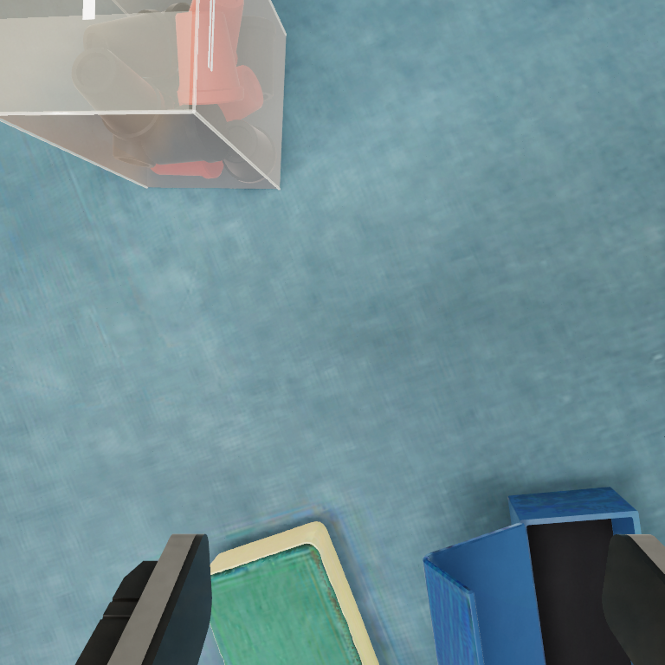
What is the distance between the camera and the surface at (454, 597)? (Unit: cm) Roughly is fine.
That's 20 cm.

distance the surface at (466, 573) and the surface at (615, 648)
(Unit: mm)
That's roughly 111 mm.

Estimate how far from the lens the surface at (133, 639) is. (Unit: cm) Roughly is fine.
8 cm.

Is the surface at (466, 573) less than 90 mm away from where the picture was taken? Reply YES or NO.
NO

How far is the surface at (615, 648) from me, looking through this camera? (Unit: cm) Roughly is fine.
About 27 cm from the camera.

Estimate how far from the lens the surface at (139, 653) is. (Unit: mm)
Looks like 79 mm.

